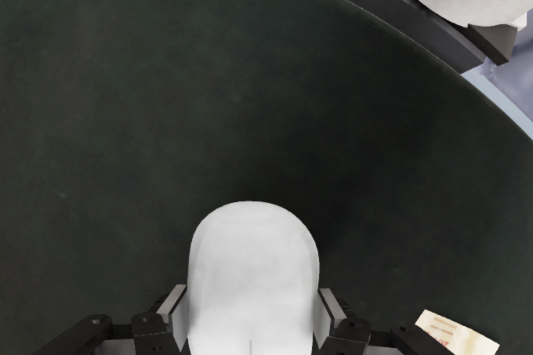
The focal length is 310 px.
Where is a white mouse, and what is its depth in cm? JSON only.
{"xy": [269, 259], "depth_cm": 12.0}
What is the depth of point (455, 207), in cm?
21.6
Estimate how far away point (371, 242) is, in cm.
21.9
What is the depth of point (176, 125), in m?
0.205
